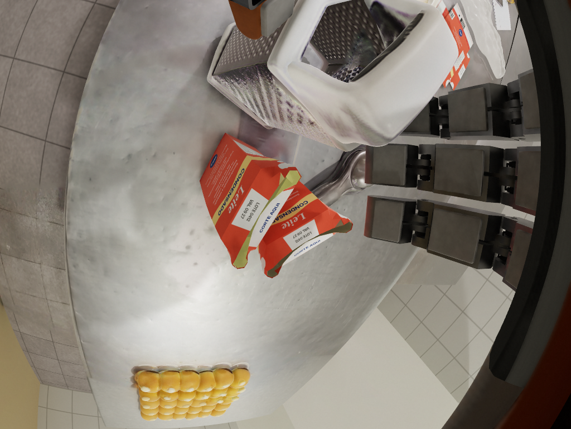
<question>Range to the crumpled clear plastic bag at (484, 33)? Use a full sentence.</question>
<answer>The depth at the crumpled clear plastic bag at (484, 33) is 30.0 cm.</answer>
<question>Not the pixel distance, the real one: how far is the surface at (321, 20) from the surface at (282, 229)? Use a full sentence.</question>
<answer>The surface at (321, 20) and the surface at (282, 229) are 19.6 cm apart.</answer>
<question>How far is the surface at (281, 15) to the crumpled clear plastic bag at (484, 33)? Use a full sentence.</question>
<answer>The vector from the surface at (281, 15) to the crumpled clear plastic bag at (484, 33) has a length of 53.8 cm.</answer>
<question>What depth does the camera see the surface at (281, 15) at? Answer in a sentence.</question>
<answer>The distance between the camera and the surface at (281, 15) comes out to 9.2 cm.</answer>
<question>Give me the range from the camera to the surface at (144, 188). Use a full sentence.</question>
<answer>As far as I can tell, the surface at (144, 188) is 26.2 cm from the camera.</answer>
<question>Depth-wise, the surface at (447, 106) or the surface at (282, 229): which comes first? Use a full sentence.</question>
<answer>Checking the surface at (447, 106) against the surface at (282, 229), the one with less depth is the surface at (447, 106).</answer>
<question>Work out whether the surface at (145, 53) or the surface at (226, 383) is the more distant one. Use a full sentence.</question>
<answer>Given the surface at (145, 53) and the surface at (226, 383), the farther one from the lens is the surface at (226, 383).</answer>
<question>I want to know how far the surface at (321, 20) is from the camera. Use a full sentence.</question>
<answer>The estimated depth of the surface at (321, 20) from the camera is 17.6 cm.</answer>
